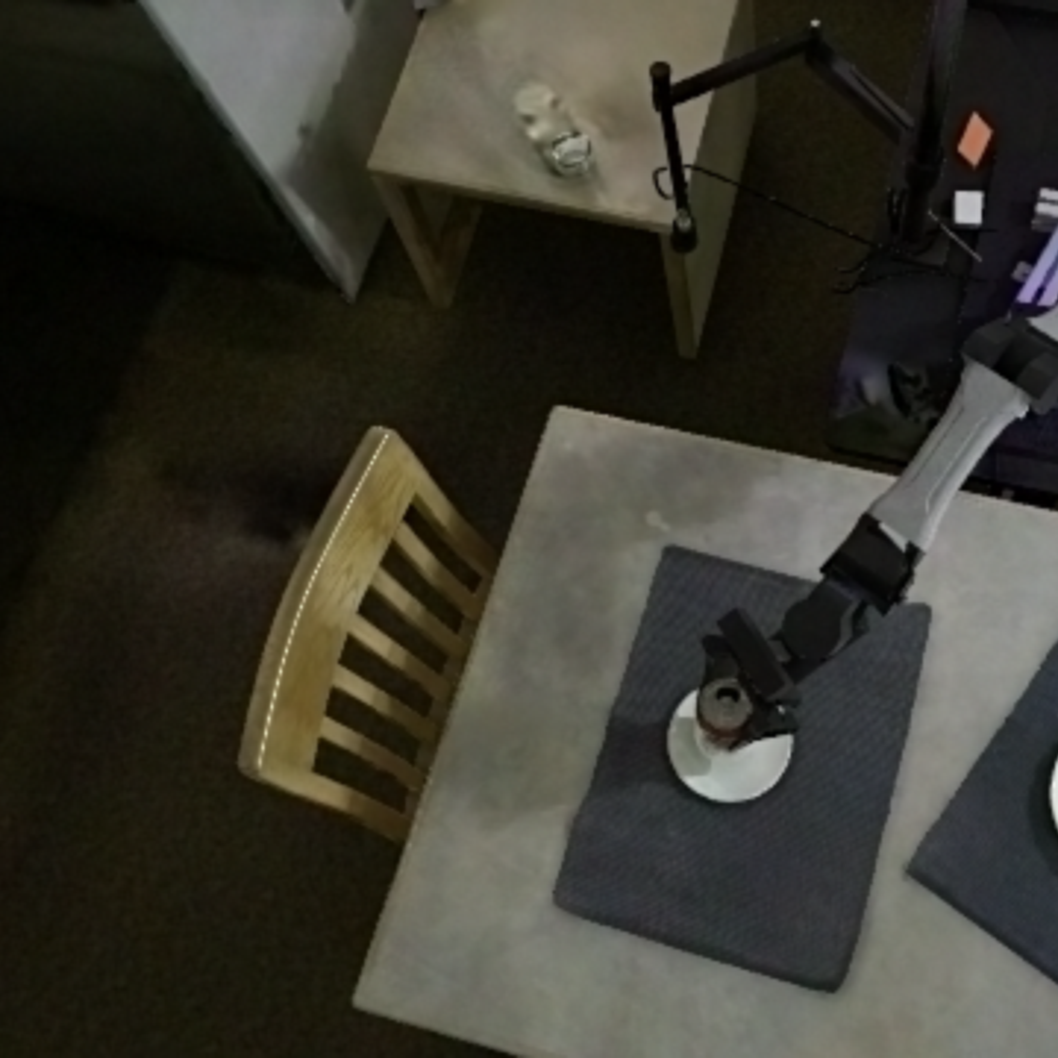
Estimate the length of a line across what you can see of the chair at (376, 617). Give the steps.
Physical span ~ 41.0 cm
Opposite edges: (315, 804), (425, 473)
Apparent span = sqrt((425 - 315)**2 + (804 - 473)**2) = 349 px
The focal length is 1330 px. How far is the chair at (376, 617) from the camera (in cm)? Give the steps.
Depth = focal length * physical span / apparent span = 1330 * 41.0 / 349 = 156.2 cm
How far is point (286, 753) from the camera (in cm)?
143.7
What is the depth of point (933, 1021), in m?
1.39
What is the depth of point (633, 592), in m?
1.59
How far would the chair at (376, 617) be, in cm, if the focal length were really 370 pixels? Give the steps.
Depth = focal length * physical span / apparent span = 370 * 41.0 / 349 = 43.5 cm
